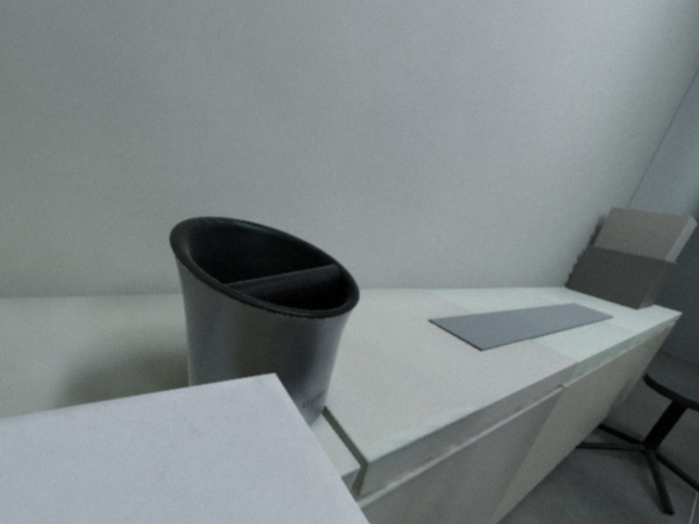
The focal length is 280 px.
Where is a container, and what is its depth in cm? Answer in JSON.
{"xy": [278, 259], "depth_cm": 33.6}
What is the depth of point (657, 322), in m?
1.20
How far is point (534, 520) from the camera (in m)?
1.03
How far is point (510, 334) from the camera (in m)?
0.66
